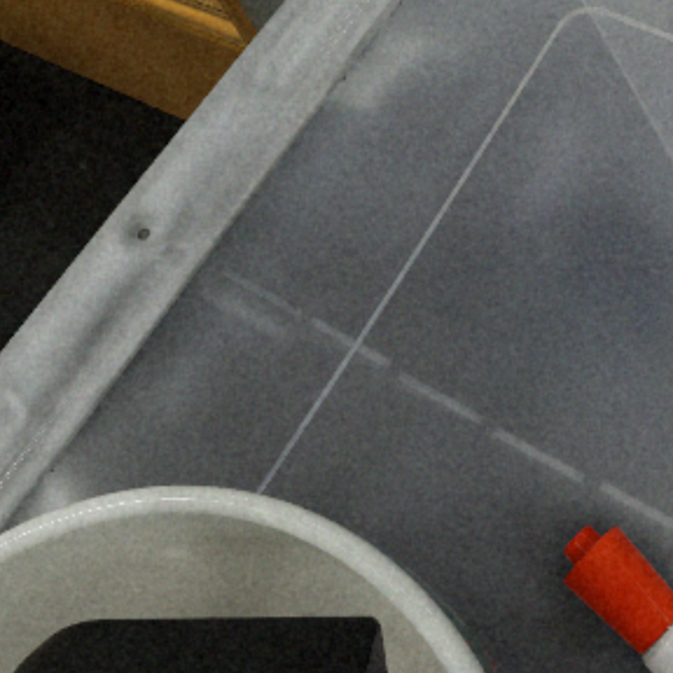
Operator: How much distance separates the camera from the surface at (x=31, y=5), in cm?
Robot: approx. 97.2cm
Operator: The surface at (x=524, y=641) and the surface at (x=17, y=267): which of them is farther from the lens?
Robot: the surface at (x=17, y=267)
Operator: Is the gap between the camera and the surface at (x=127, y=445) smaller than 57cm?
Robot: yes
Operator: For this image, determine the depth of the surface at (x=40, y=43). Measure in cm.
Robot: approx. 108.9cm
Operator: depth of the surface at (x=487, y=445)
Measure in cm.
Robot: approx. 22.6cm
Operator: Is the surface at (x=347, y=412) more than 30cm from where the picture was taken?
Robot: no
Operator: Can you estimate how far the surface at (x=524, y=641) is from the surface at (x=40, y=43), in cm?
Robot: approx. 106.8cm
